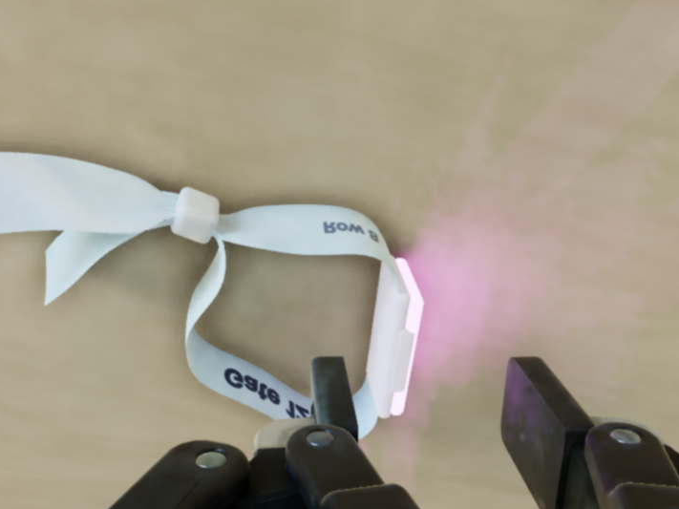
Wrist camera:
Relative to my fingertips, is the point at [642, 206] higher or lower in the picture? higher
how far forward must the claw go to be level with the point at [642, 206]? 4.4 centimetres
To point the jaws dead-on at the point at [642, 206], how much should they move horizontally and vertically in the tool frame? right: 6.5 centimetres, up: 3.4 centimetres
